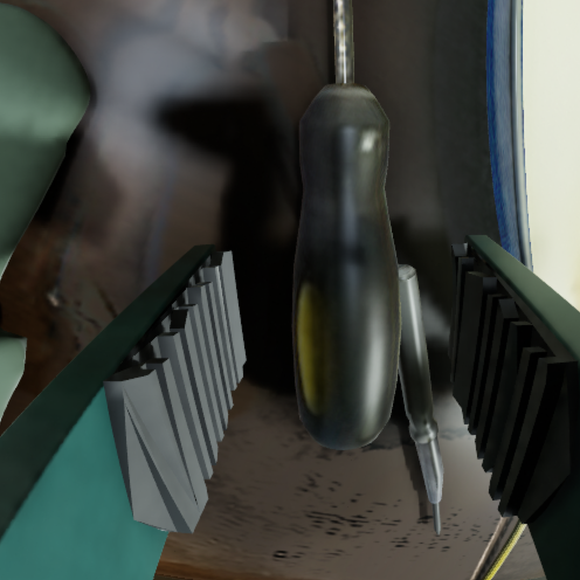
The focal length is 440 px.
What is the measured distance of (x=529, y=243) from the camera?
0.080m

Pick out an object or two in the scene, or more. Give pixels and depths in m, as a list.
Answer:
- grey precision screwdriver (419, 373): 0.125 m
- yellow black screwdriver (329, 295): 0.095 m

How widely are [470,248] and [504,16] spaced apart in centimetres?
4.6

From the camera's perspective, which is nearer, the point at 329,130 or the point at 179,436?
the point at 179,436

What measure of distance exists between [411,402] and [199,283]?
0.091m

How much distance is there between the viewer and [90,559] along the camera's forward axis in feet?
0.105

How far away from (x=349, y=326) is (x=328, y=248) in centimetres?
1.8

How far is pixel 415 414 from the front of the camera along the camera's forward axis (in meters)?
0.132

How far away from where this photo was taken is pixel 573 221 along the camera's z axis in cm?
10.2

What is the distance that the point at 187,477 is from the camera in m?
0.049

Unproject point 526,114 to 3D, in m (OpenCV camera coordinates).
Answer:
(0.055, -0.042, 0.088)

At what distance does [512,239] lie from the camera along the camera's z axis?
8.6cm

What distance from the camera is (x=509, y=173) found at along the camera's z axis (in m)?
0.078

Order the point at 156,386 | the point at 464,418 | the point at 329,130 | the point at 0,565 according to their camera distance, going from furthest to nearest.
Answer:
the point at 329,130
the point at 464,418
the point at 156,386
the point at 0,565

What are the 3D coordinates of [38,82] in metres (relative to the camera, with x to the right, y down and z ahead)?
(-0.050, -0.041, 0.072)

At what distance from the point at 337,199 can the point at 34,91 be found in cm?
6.6

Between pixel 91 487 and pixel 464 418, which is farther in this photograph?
pixel 464 418

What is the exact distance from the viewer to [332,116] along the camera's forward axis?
8.5 cm
